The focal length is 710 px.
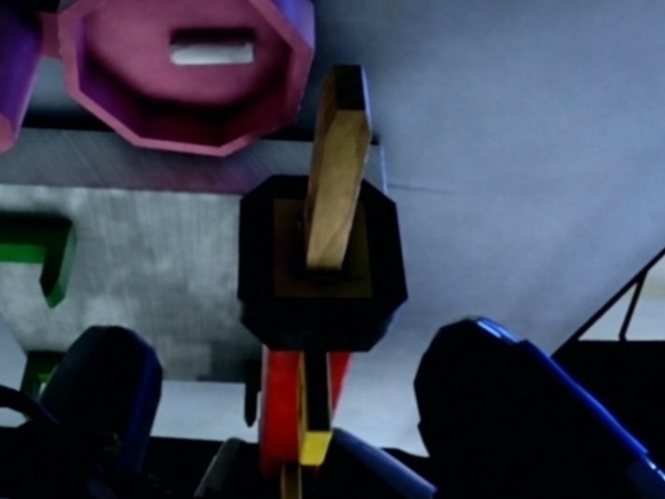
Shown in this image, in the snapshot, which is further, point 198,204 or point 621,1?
point 198,204

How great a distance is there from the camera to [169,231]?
0.661ft

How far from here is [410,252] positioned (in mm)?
257

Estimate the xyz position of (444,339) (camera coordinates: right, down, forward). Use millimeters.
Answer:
(21, 17, 140)

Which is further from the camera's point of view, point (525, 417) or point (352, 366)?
point (352, 366)

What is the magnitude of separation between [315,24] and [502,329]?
85 millimetres

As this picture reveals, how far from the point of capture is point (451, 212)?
23.7 centimetres

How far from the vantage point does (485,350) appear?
0.133 meters

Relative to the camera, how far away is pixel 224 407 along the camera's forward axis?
0.383 metres

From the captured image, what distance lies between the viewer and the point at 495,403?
0.125 m

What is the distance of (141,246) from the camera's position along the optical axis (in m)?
0.208

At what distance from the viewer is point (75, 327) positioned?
25.1cm

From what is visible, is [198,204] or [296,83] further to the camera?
[198,204]

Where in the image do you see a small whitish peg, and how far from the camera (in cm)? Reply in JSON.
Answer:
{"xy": [234, 49], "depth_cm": 16.4}

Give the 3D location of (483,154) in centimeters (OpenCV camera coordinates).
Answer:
(4.4, -2.8, 21.3)

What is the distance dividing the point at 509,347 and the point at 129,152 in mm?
115

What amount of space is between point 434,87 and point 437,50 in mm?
13
